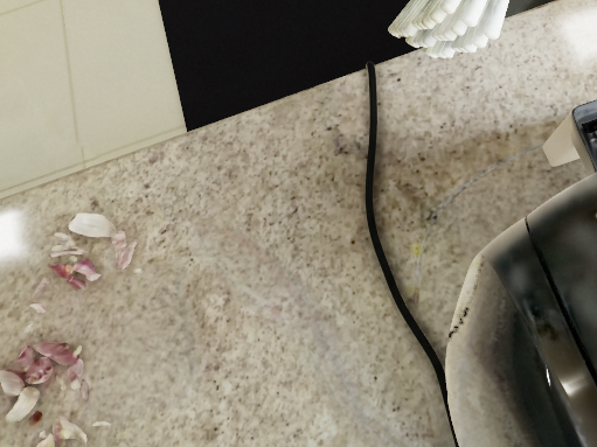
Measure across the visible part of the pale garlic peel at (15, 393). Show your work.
Real span ≈ 3.6 cm
Opposite edges: (6, 370), (25, 416)
Apparent span = √((25 - 6)² + (416 - 370)²) = 50 px
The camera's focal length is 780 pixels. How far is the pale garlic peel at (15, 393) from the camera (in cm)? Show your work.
Depth = focal length · real span / apparent span = 780 · 3.6 / 50 = 56.2 cm
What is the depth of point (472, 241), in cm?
56.0
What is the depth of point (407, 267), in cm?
55.8
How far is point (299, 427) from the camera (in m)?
0.518
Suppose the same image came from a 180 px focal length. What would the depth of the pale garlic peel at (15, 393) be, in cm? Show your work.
Depth = focal length · real span / apparent span = 180 · 3.6 / 50 = 13.0 cm
